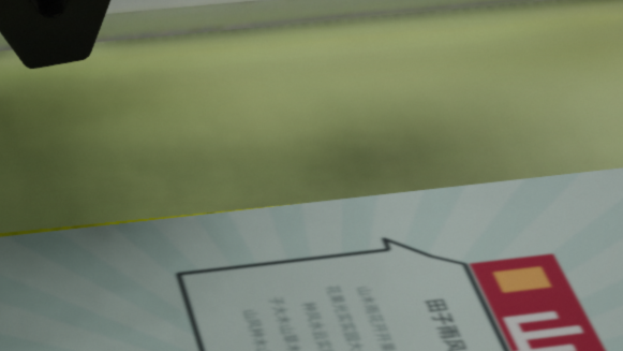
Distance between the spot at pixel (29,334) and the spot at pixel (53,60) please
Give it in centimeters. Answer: 8.2 centimetres.
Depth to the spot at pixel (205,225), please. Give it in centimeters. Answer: 49.5 centimetres.
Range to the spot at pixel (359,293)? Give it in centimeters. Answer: 47.6 centimetres.
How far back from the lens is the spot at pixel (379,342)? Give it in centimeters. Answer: 46.3 centimetres.
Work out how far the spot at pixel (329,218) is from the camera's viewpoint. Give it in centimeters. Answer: 49.8 centimetres.
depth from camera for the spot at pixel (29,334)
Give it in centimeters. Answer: 46.3 centimetres.
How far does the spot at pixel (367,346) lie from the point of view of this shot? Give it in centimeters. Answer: 46.2 centimetres.
